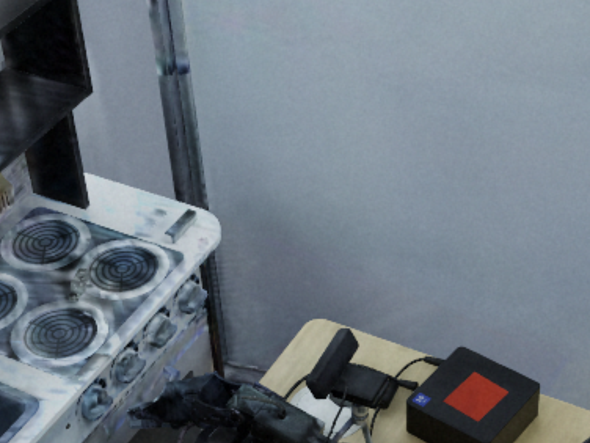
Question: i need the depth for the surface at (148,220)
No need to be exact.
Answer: Looks like 2.0 m.

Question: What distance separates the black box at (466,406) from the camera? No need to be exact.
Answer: Close to 1.7 m.

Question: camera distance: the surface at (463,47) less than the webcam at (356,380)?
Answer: No.

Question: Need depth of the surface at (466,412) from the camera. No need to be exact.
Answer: 1.7 m, roughly.

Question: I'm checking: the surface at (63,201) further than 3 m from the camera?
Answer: No.

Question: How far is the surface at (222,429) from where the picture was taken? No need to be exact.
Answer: Around 1.6 m.

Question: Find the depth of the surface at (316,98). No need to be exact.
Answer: Estimated at 2.2 m.

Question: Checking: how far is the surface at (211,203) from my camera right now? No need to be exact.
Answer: About 2.4 m from the camera.

